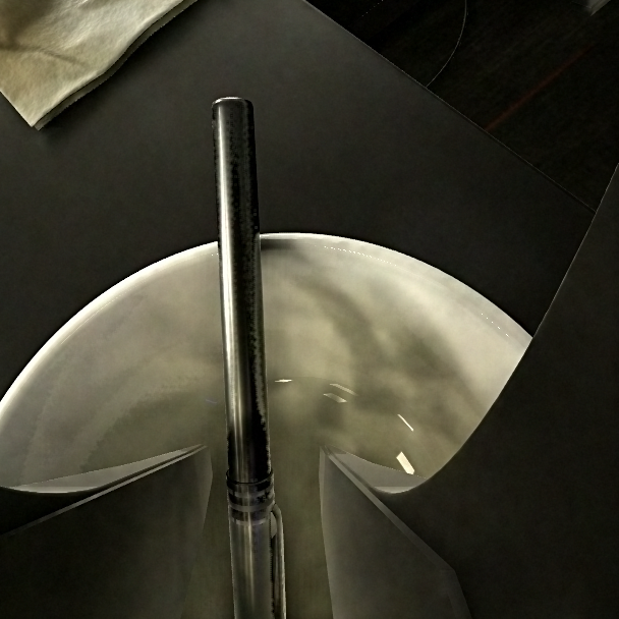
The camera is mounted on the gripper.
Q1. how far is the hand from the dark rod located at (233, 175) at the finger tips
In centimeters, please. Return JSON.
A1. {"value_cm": 7.1}

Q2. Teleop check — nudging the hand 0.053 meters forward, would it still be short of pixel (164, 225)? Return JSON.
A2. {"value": true}

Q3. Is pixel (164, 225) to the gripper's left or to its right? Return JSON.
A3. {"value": "left"}

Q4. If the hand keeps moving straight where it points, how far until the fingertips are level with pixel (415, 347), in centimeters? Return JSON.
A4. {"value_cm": 1.4}

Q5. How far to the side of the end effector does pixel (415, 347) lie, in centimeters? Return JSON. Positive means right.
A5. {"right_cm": 3.9}

